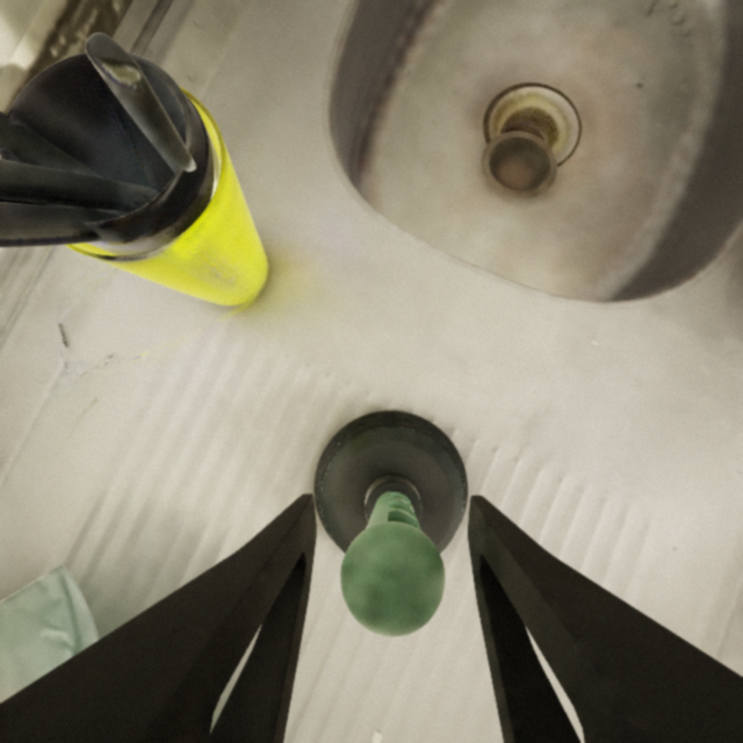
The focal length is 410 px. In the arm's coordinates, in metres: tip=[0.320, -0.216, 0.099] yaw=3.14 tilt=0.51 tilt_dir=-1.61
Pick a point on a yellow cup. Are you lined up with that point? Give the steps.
Yellow cup: at (204, 260)
Spot straight below the gripper: (386, 466)
Gap right in the image ≈ -0.081 m
Gap up in the image ≈ 0.095 m
Image right, in the arm's axes = (cos(yaw), sin(yaw)) = (cos(3.14), sin(3.14)) = (-1.000, 0.002)
Image up, in the arm's axes = (-sin(yaw), cos(yaw)) = (-0.002, -1.000)
Move = gap right × image right + gap up × image up = -0.081 × (-1.000, 0.002) + 0.095 × (-0.002, -1.000) = (0.081, -0.095) m
Target = tip + move = (0.320, -0.216) + (0.081, -0.095) = (0.401, -0.311) m
Length of the move = √(0.081² + (-0.095)²) = 0.125 m
Lined up (within 0.02 m)? 0.125 ≥ 0.02, so no
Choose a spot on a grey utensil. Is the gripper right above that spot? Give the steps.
Grey utensil: at (117, 72)
Spot straight below the gripper: (386, 466)
Gap right in the image ≈ -0.059 m
Gap up in the image ≈ 0.101 m
Image right, in the arm's axes = (cos(yaw), sin(yaw)) = (cos(3.14), sin(3.14)) = (-1.000, 0.002)
Image up, in the arm's axes = (-sin(yaw), cos(yaw)) = (-0.002, -1.000)
Move = gap right × image right + gap up × image up = -0.059 × (-1.000, 0.002) + 0.101 × (-0.002, -1.000) = (0.059, -0.101) m
Target = tip + move = (0.320, -0.216) + (0.059, -0.101) = (0.379, -0.317) m
Length of the move = √(0.059² + (-0.101)²) = 0.117 m
Lined up (within 0.02 m)? 0.117 ≥ 0.02, so no
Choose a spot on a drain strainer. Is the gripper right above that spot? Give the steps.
Drain strainer: at (524, 159)
Spot straight below the gripper: (386, 466)
Gap right in the image ≈ 0.135 m
Gap up in the image ≈ 0.268 m
Image right, in the arm's axes = (cos(yaw), sin(yaw)) = (cos(3.14), sin(3.14)) = (-1.000, 0.002)
Image up, in the arm's axes = (-sin(yaw), cos(yaw)) = (-0.002, -1.000)
Move = gap right × image right + gap up × image up = 0.135 × (-1.000, 0.002) + 0.268 × (-0.002, -1.000) = (-0.136, -0.268) m
Target = tip + move = (0.320, -0.216) + (-0.136, -0.268) = (0.184, -0.484) m
Length of the move = √((-0.136)² + (-0.268)²) = 0.301 m
Lined up (within 0.02 m)? 0.301 ≥ 0.02, so no
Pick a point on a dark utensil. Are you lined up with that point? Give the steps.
Dark utensil: at (71, 190)
Spot straight below the gripper: (386, 466)
Gap right in the image ≈ -0.109 m
Gap up in the image ≈ 0.104 m
Image right, in the arm's axes = (cos(yaw), sin(yaw)) = (cos(3.14), sin(3.14)) = (-1.000, 0.002)
Image up, in the arm's axes = (-sin(yaw), cos(yaw)) = (-0.002, -1.000)
Move = gap right × image right + gap up × image up = -0.109 × (-1.000, 0.002) + 0.104 × (-0.002, -1.000) = (0.109, -0.104) m
Target = tip + move = (0.320, -0.216) + (0.109, -0.104) = (0.429, -0.320) m
Length of the move = √(0.109² + (-0.104)²) = 0.151 m
Lined up (within 0.02 m)? 0.151 ≥ 0.02, so no
